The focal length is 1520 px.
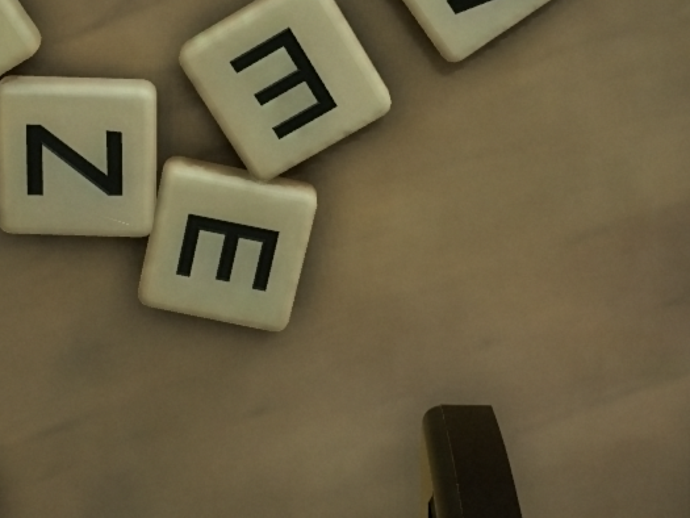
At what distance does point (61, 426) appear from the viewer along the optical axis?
198 mm

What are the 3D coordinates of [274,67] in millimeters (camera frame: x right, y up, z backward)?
(-8, 22, -175)

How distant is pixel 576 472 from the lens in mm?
203

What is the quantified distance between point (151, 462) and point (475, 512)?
0.070 m

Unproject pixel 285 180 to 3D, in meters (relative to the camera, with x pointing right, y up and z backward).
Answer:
(-0.007, 0.009, -0.183)

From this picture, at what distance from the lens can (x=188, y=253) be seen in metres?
0.184

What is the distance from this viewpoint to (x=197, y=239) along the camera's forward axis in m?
0.183

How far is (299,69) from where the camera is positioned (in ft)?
0.575

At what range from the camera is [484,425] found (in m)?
0.159

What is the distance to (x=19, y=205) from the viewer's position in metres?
0.180

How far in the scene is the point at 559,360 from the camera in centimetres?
19.7

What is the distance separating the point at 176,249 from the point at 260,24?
3.0cm

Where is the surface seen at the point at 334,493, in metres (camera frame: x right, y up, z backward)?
(-0.001, -0.031, -0.203)

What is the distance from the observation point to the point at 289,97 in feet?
0.579

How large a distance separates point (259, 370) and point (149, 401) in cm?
1.5
